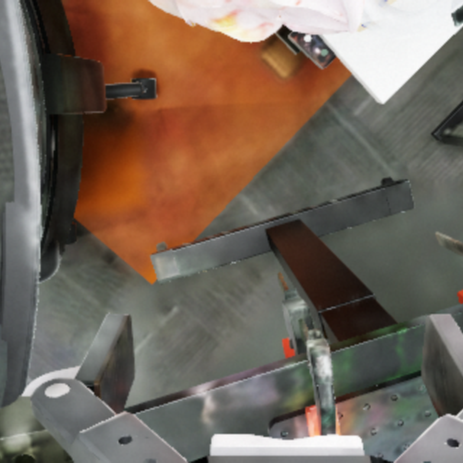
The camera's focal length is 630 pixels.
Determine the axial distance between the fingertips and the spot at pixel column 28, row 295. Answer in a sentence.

Along where the gripper points, the separation between its tips and the spot at pixel column 28, row 295 is 14.4 centimeters.

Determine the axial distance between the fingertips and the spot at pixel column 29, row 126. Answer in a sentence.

Along where the gripper points, the separation between its tips and the spot at pixel column 29, row 126 is 15.7 centimeters.

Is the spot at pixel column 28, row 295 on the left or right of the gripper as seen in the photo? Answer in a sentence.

In the photo, the spot at pixel column 28, row 295 is found to the left of the gripper.

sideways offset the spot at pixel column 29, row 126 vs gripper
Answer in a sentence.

In the left-right direction, the spot at pixel column 29, row 126 is displaced from the claw by 12.9 centimeters left.

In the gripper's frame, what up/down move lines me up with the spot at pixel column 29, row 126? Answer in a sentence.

The up/down offset of the spot at pixel column 29, row 126 from the tool axis, in the gripper's frame, is 3.5 centimeters up.

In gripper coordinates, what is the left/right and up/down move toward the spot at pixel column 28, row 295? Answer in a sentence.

The in-plane displacement from the gripper axis to the spot at pixel column 28, row 295 amounts to 13.7 centimeters left and 5.9 centimeters down.

